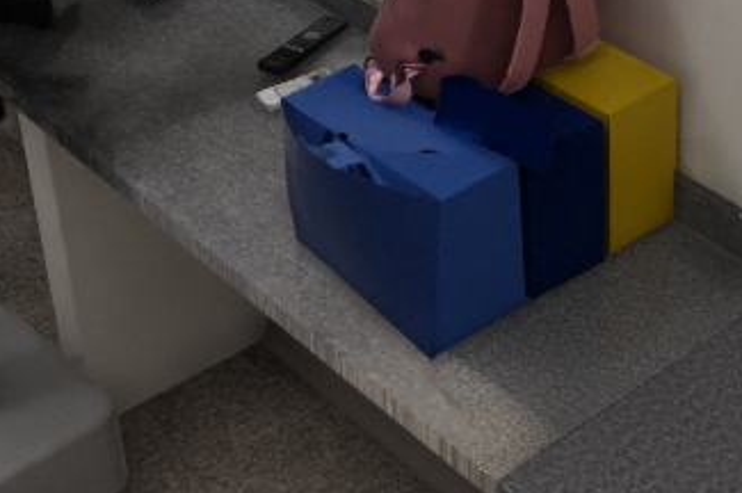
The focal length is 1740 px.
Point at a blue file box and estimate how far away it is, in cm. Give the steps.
Position in the image: (462, 265)
Endpoints: (288, 93), (522, 305)
Size in the image = √((522 − 288)² + (305 − 93)²) = 316 px
Physical size ≈ 45.0 cm
Distance from the camera = focal length × physical size ÷ size in the image = 1740 × 45.0 ÷ 316 = 247.8 cm
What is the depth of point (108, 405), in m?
3.282
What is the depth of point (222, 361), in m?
3.787
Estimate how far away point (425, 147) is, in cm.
237.7
